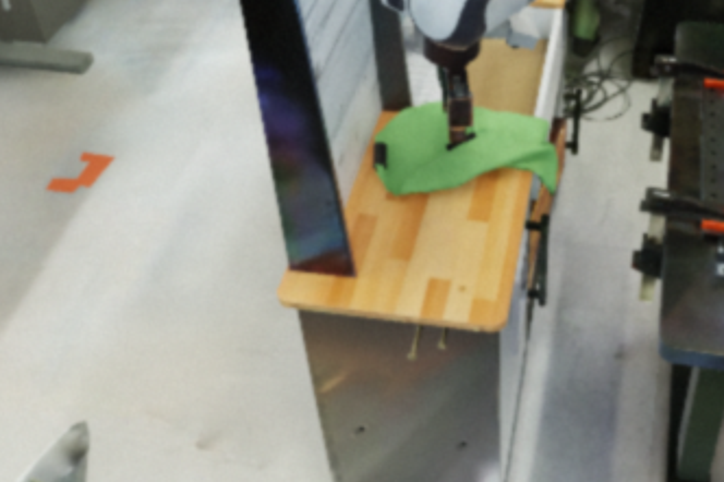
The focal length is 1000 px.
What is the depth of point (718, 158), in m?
1.225
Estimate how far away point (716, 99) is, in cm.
131.4
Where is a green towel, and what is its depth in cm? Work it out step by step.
Position in the image: (498, 142)
Edges: (373, 148), (556, 148)
Size in the image = 556 - 373 = 183 px
Real size ≈ 26.4 cm
Depth = focal length × real size / size in the image = 1000 × 26.4 / 183 = 144.3 cm
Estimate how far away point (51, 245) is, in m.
2.107
